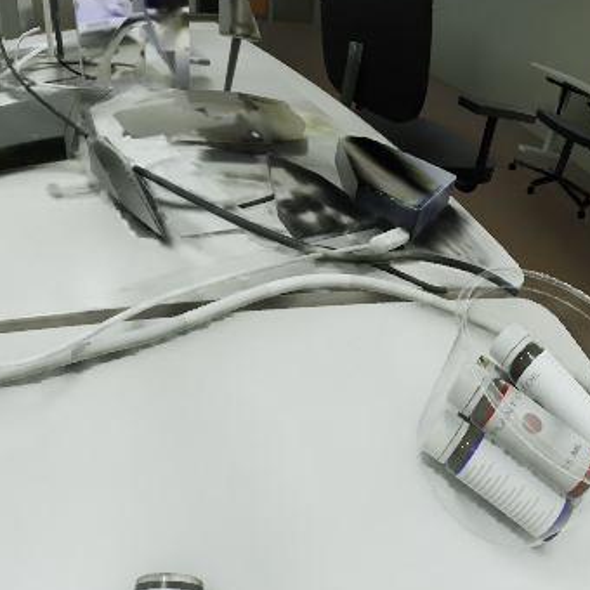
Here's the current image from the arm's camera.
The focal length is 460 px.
| the container at (x=540, y=495) depth from viewpoint | 6 inches. |
| the flat black box at (x=11, y=125) depth from viewpoint | 17 inches. |
| point (x=209, y=257) depth from viewpoint | 12 inches. |
